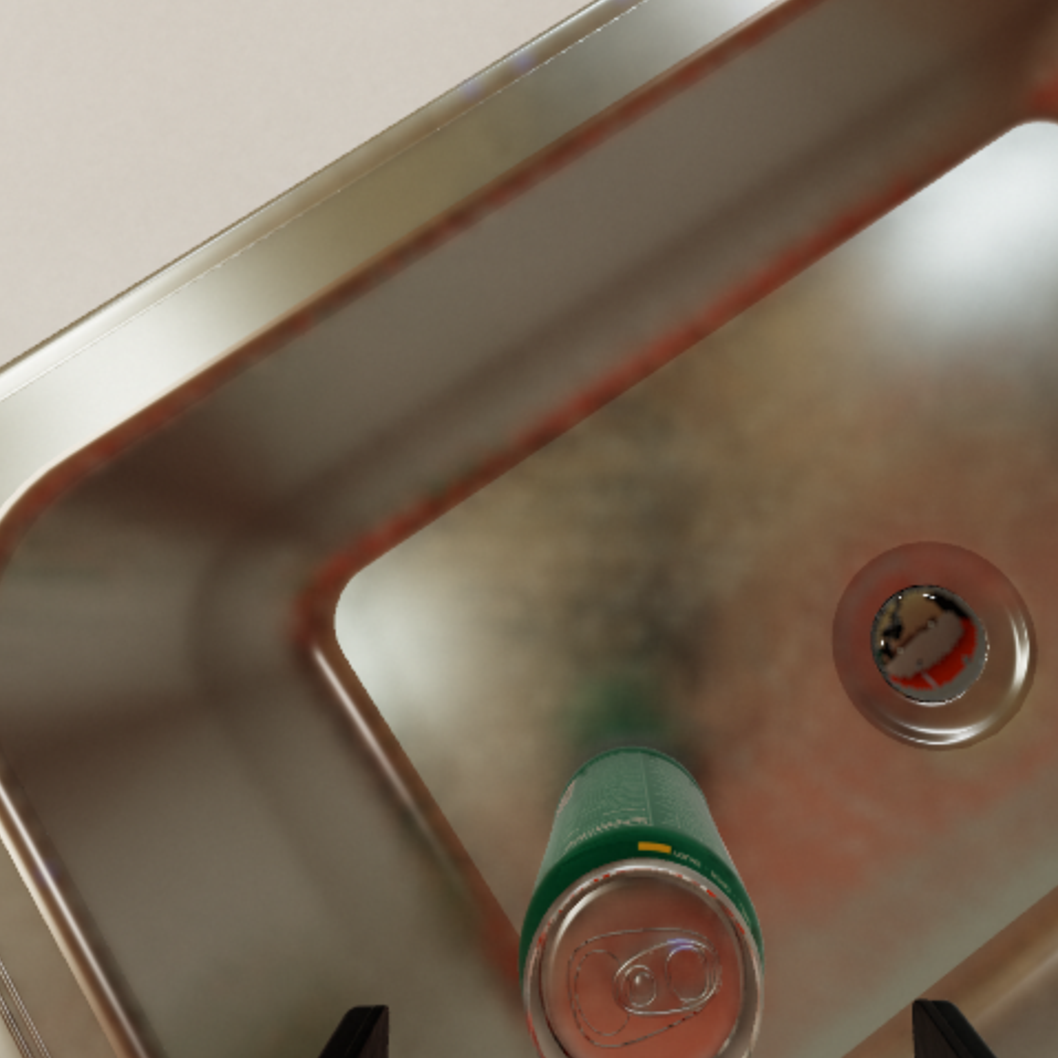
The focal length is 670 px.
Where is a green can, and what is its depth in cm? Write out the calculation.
Position in the image: (639, 979)
Edge pixels: (521, 936), (762, 936)
Span in pixels = 762 - 521 = 241 px
Actual span: about 5.3 cm
Distance from the camera = focal length * actual span / span in pixels = 670 * 5.3 / 241 = 14.7 cm
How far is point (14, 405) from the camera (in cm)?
15.3
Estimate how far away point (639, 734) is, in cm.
24.6
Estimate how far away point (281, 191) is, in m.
0.163
